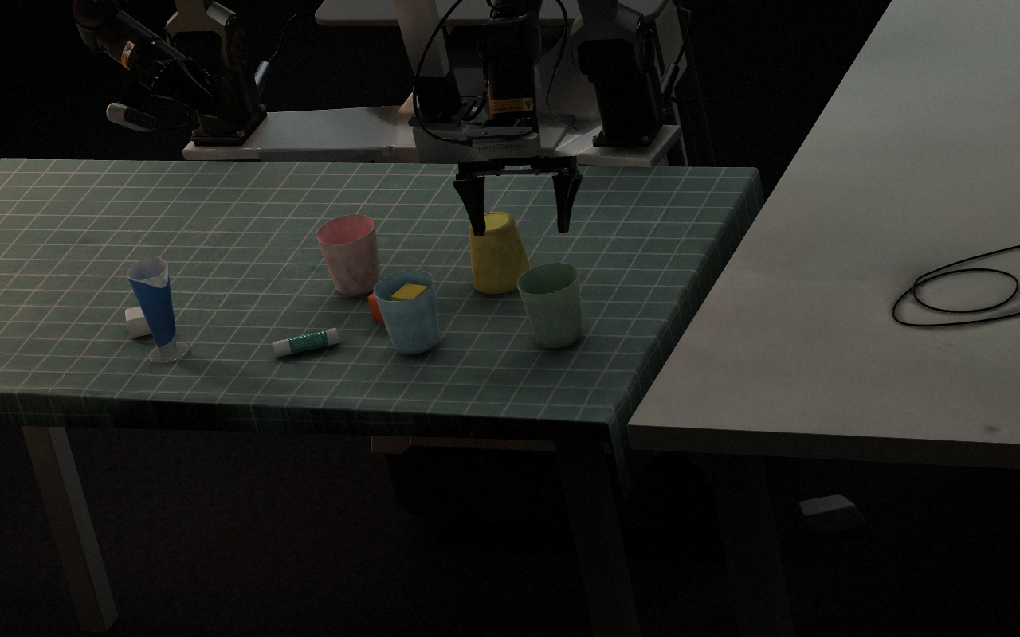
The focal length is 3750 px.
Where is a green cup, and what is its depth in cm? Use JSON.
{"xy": [555, 316], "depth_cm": 447.5}
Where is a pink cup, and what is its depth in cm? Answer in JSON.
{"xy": [359, 265], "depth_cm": 468.3}
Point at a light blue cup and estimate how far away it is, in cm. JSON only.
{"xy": [422, 332], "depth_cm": 453.7}
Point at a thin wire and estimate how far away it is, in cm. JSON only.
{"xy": [992, 252], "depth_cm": 451.1}
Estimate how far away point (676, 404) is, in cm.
434.6
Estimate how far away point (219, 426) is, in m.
4.561
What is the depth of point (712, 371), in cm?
439.7
